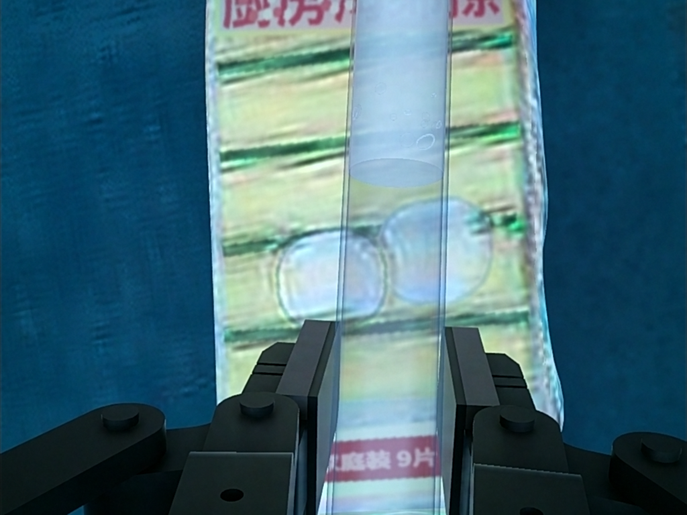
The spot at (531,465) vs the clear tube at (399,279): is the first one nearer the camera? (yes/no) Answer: yes
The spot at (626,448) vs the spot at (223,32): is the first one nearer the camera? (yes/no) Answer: yes
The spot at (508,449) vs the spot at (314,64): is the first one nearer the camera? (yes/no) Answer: yes
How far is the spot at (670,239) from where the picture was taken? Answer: 317 mm
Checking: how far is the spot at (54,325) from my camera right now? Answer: 350 mm
